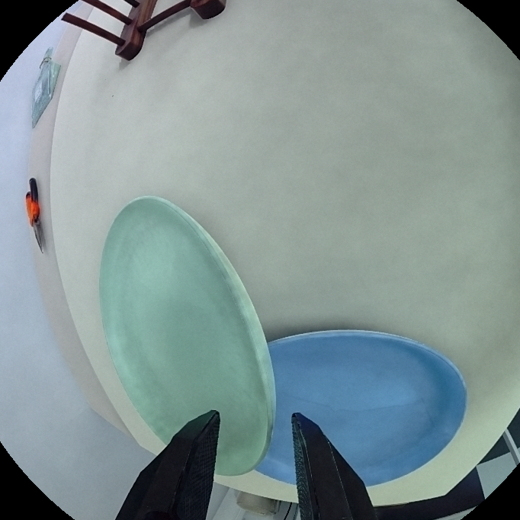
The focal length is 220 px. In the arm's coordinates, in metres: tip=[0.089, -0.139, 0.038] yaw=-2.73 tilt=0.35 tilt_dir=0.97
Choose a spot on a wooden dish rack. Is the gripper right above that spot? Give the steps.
Wooden dish rack: pixel (133, 49)
Spot straight below the gripper: (269, 399)
Error right in the image: about -0.152 m
Error up in the image: about 0.254 m
Image right, in the arm's axes = (cos(yaw), sin(yaw)) = (cos(-2.73), sin(-2.73)) = (-0.916, -0.400)
Image up, in the arm's axes = (-sin(yaw), cos(yaw)) = (0.400, -0.916)
Move = error right * image right + error up * image up = -0.152 * (-0.916, -0.400) + 0.254 * (0.400, -0.916) = (0.241, -0.172) m
Target = tip + move = (0.089, -0.139) + (0.241, -0.172) = (0.330, -0.311) m
Length of the move = sqrt(0.241^2 + (-0.172)^2) = 0.296 m
Lined up (within 0.02 m)? 0.296 >= 0.02, so no
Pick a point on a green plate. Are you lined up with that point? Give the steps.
Green plate: pixel (164, 339)
Spot straight below the gripper: (269, 399)
Error right in the image: about -0.089 m
Error up in the image: about -0.010 m (measured in the arm's xy plane; from this camera angle, the point appears above the landing spot)
Image right, in the arm's axes = (cos(yaw), sin(yaw)) = (cos(-2.73), sin(-2.73)) = (-0.916, -0.400)
Image up, in the arm's axes = (-sin(yaw), cos(yaw)) = (0.400, -0.916)
Move = error right * image right + error up * image up = -0.089 * (-0.916, -0.400) + (-0.010) * (0.400, -0.916) = (0.078, 0.045) m
Target = tip + move = (0.089, -0.139) + (0.078, 0.045) = (0.167, -0.094) m
Length of the move = sqrt(0.078^2 + 0.045^2) = 0.090 m
Lined up (within 0.02 m)? 0.090 >= 0.02, so no
